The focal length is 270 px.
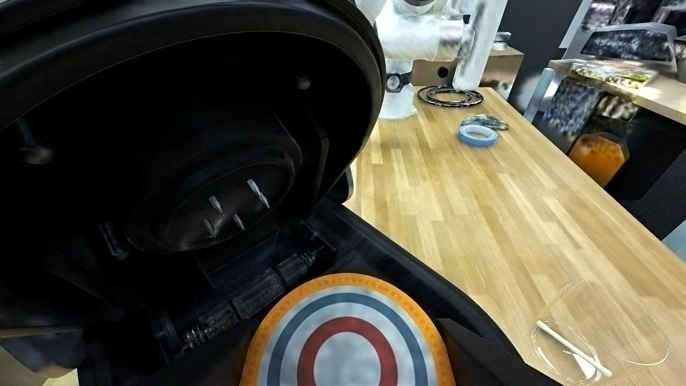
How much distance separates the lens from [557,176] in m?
0.627

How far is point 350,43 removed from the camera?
5.0 cm

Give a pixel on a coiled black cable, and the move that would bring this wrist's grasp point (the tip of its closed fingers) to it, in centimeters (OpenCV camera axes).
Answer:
(455, 104), offset (40.0, -35.4, 86.8)

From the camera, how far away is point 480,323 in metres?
0.099

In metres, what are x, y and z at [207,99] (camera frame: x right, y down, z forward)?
(-0.031, -0.021, 0.061)

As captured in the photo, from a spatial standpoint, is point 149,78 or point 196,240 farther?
point 196,240

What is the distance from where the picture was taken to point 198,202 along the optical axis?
66 mm

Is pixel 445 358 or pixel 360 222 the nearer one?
pixel 445 358

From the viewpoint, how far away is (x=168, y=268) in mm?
131

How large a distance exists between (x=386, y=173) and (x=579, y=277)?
39.0 centimetres

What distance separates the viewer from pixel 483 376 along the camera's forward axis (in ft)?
0.170

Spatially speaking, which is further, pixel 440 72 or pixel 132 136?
pixel 440 72

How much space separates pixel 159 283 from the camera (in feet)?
0.411

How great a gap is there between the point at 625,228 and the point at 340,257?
2.104ft

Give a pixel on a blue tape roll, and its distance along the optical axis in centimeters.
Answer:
[470,127], 79.4 centimeters

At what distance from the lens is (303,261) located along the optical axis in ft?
0.407

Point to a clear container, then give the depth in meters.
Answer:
(575, 341), 0.273 meters

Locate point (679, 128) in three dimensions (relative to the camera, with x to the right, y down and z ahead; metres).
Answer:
(1.216, -0.232, 0.966)

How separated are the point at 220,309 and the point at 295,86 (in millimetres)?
89

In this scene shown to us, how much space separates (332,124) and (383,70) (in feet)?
0.124
